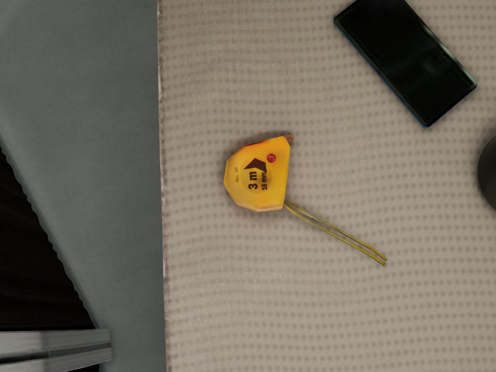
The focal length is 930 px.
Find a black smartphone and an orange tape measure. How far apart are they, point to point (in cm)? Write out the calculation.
Black smartphone: at (408, 50), depth ~ 98.7 cm
Orange tape measure: at (254, 189), depth ~ 95.4 cm
Gap across the image ~ 22.2 cm
Depth gap = 98.7 - 95.4 = 3.3 cm
Distance = sqrt(gap across the image**2 + depth gap**2) = sqrt(22.2**2 + 3.3**2) = 22.4 cm
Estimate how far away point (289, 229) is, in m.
0.977
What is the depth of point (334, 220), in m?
0.976
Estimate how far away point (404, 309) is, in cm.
96.0
